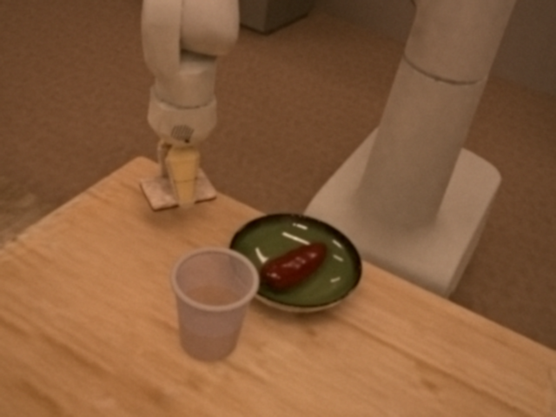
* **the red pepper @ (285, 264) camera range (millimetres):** 866
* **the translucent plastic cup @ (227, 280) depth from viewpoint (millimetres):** 779
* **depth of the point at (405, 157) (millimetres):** 1119
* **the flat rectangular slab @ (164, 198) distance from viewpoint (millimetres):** 905
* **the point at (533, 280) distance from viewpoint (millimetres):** 1644
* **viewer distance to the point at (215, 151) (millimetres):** 1918
